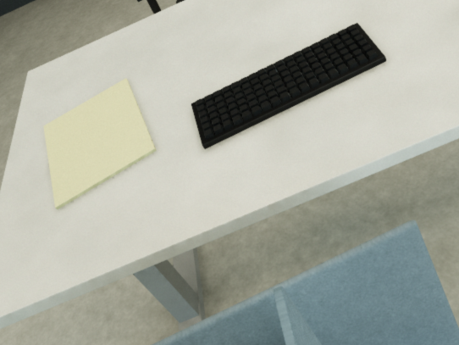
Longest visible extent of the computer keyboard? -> close to 0.355 m
